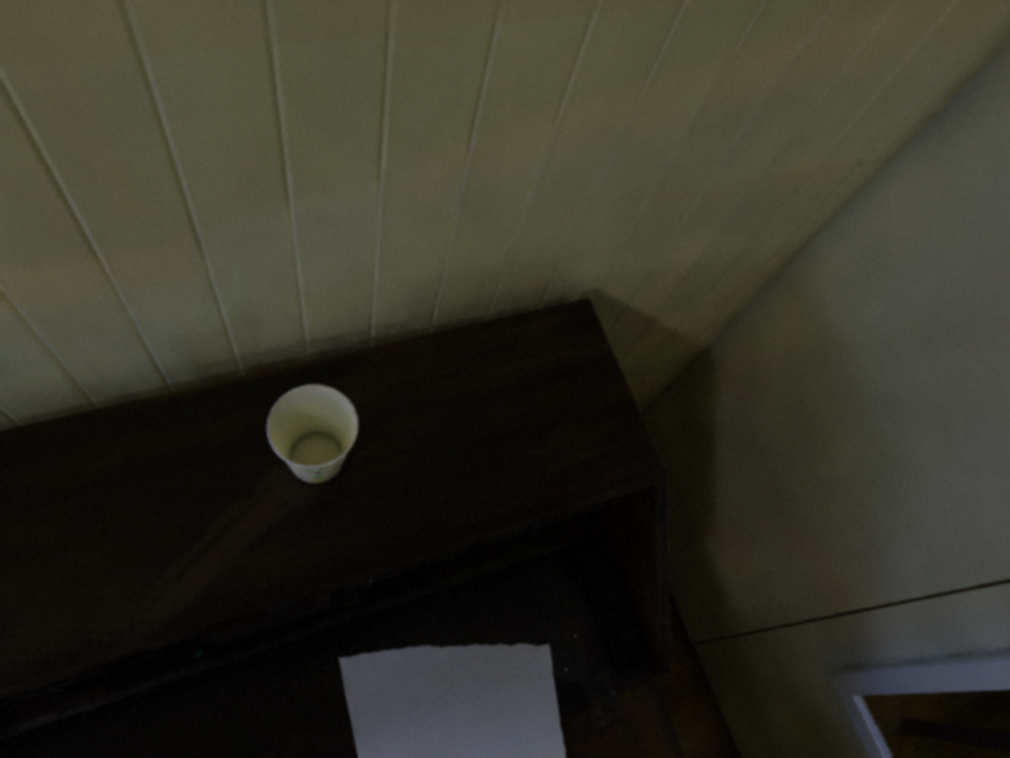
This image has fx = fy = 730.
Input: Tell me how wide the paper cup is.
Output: roughly 9 cm
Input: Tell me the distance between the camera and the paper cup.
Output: roughly 84 cm
